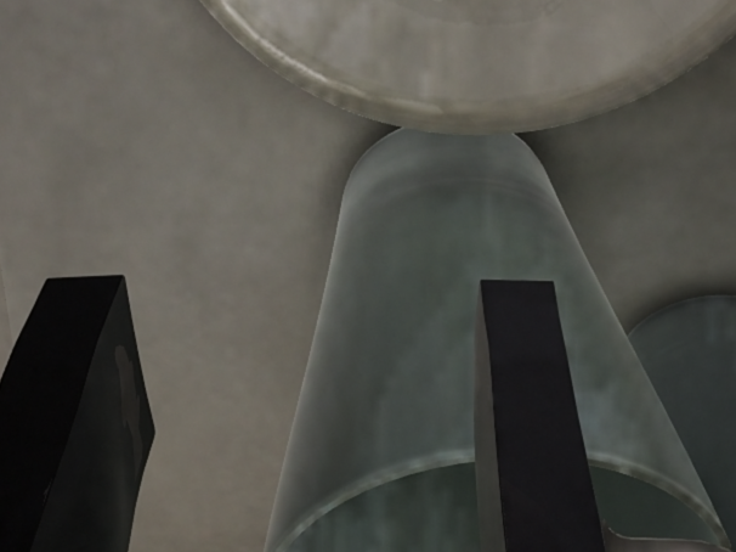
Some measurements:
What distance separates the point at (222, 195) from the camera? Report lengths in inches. 12.0 inches
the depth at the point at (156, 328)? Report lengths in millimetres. 335 millimetres
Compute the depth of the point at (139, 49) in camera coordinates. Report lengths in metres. 0.277 metres
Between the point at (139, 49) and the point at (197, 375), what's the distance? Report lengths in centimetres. 11.2 centimetres
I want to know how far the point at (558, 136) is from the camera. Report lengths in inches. 11.6 inches
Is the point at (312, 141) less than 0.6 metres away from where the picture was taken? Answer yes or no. yes
